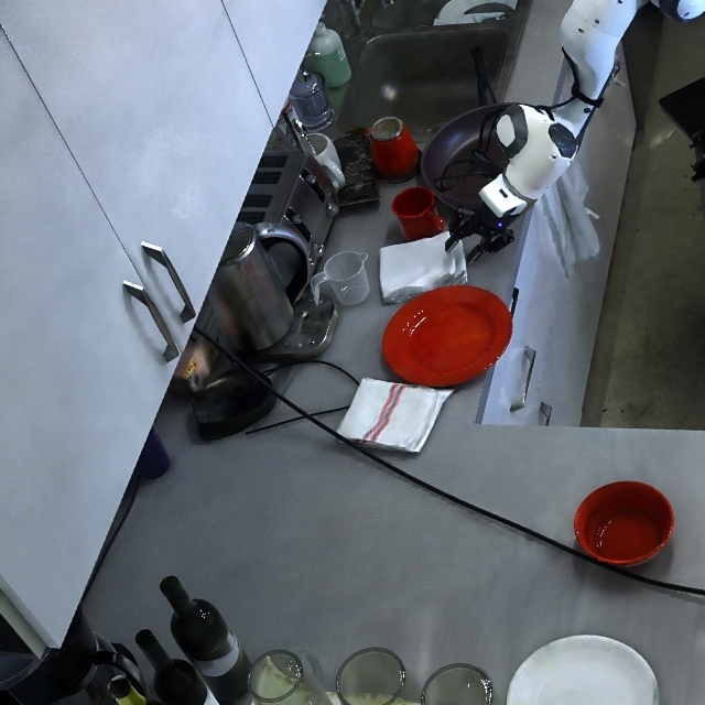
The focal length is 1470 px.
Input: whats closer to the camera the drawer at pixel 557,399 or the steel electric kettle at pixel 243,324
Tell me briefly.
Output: The steel electric kettle sits closer.
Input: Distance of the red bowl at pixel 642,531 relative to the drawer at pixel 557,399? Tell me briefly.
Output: I get 1.02 meters.
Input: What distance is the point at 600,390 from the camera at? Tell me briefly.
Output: Depth: 3.88 meters.
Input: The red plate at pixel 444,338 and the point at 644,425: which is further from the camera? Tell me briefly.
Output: Probably the point at 644,425.
